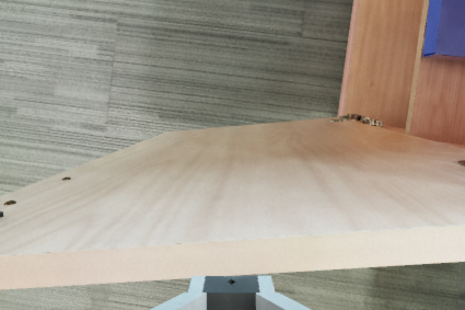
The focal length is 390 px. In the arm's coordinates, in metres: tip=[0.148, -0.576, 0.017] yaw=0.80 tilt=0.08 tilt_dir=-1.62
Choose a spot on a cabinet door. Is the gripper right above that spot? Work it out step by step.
Cabinet door: pixel (267, 187)
Going straight down, the gripper lands at: (238, 245)
Gap right in the image ~ 0.018 m
Gap up in the image ~ 0.005 m
Image right, in the arm's axes = (cos(yaw), sin(yaw)) = (cos(0.80), sin(0.80)) = (0.697, 0.717)
Image up, in the arm's axes = (-sin(yaw), cos(yaw)) = (-0.717, 0.697)
Move = gap right * image right + gap up * image up = 0.018 * (0.697, 0.717) + 0.005 * (-0.717, 0.697) = (0.009, 0.016) m
Goal = tip + move = (0.148, -0.576) + (0.009, 0.016) = (0.157, -0.560) m
Length of the move = sqrt(0.009**2 + 0.016**2) = 0.018 m
Lined up (within 0.02 m)? 0.018 < 0.02, so yes
